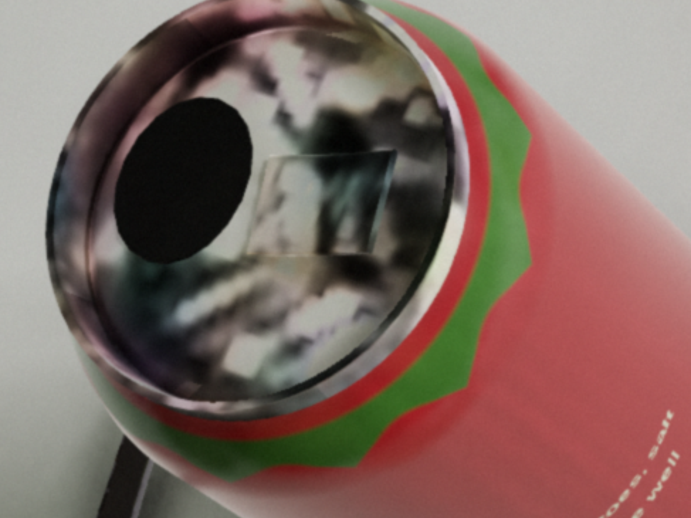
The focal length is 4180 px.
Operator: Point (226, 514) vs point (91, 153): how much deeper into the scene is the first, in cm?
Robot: Roughly 11.4 cm
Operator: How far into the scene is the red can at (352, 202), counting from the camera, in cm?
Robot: Roughly 49.3 cm
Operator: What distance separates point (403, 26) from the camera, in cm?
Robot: Roughly 50.7 cm
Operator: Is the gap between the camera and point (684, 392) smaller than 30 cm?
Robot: No
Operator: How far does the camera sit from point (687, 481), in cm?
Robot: Roughly 54.7 cm
